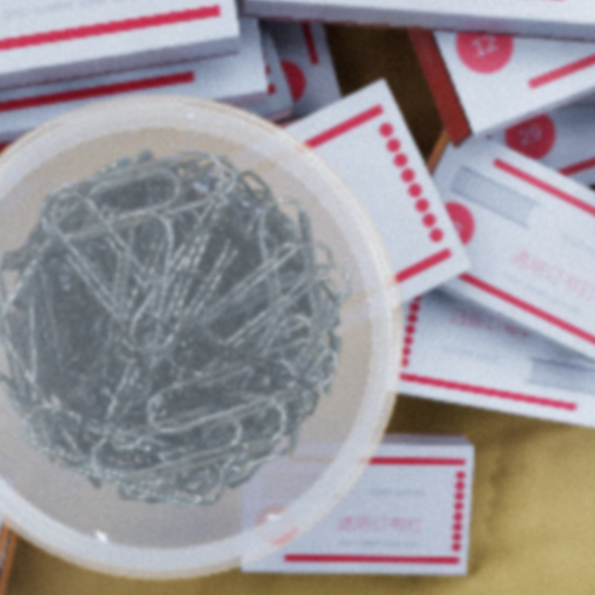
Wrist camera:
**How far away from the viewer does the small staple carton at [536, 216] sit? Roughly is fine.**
approximately 8 in

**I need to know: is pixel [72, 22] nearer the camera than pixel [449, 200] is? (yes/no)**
yes

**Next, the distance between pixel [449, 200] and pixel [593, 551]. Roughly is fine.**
approximately 4 in

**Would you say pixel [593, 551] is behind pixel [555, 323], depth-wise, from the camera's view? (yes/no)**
yes

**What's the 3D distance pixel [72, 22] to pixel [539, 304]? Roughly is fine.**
approximately 4 in

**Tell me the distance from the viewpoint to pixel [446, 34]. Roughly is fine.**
approximately 7 in

